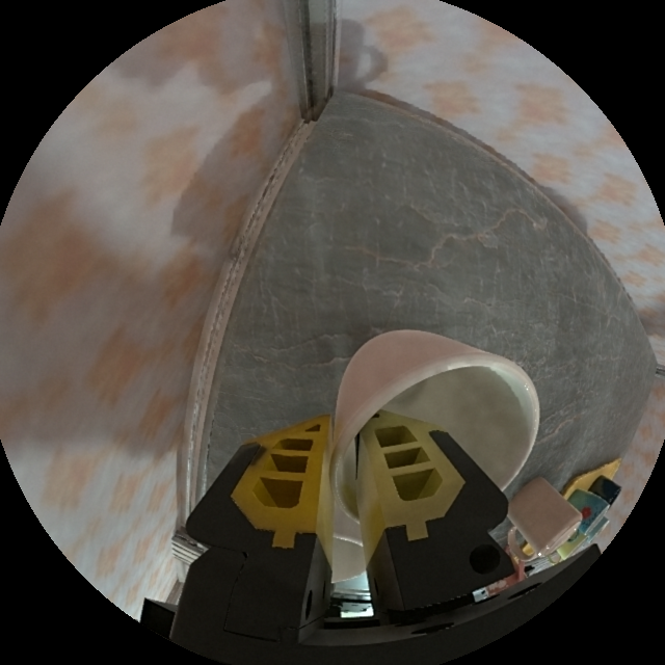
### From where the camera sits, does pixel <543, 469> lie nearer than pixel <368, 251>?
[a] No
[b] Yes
[a]

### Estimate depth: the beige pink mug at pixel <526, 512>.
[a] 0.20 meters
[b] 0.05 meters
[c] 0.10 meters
[a]

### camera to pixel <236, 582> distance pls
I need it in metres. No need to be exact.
0.02 meters.

